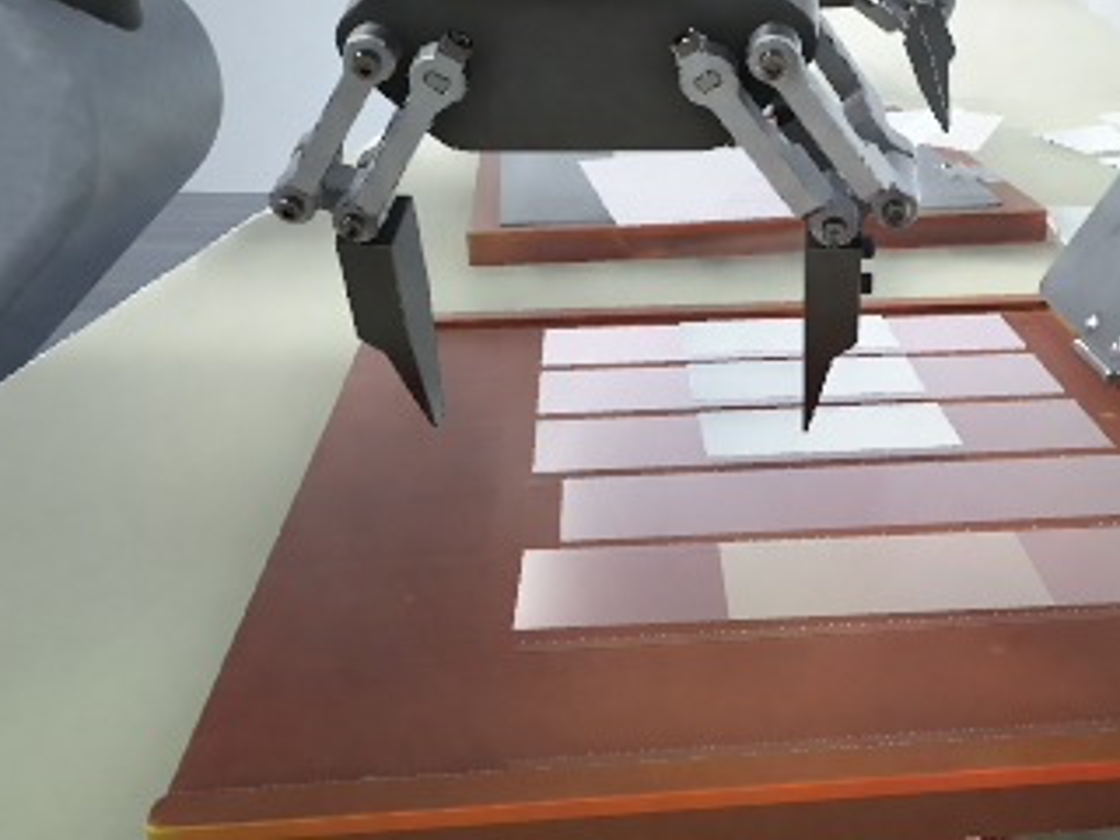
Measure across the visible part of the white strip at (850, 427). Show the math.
Actual size ≈ 7.6 cm
Edge pixels: (703, 434), (951, 423)
Size in pixels = √((951 - 703)² + (434 - 423)²) = 248 px
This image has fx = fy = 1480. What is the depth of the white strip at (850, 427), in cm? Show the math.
Distance from the camera = focal length · actual size / size in pixels = 1480 · 7.6 / 248 = 45.4 cm
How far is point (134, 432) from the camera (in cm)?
49.4
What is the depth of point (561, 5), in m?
0.28
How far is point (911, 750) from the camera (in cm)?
29.2
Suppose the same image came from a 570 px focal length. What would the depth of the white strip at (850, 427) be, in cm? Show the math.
Distance from the camera = focal length · actual size / size in pixels = 570 · 7.6 / 248 = 17.5 cm
